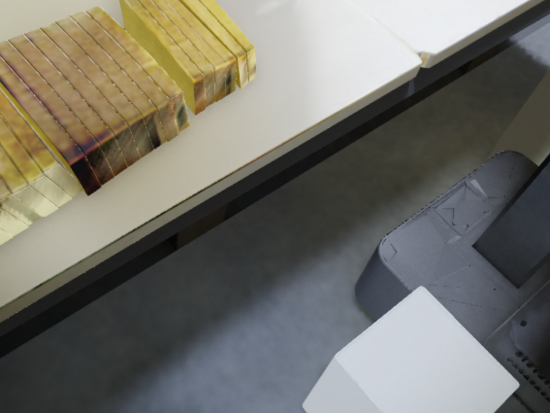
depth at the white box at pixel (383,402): 1.040 m.
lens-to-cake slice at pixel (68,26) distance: 0.421 m.
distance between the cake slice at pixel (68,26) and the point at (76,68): 0.044 m.
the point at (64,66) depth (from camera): 0.398 m.
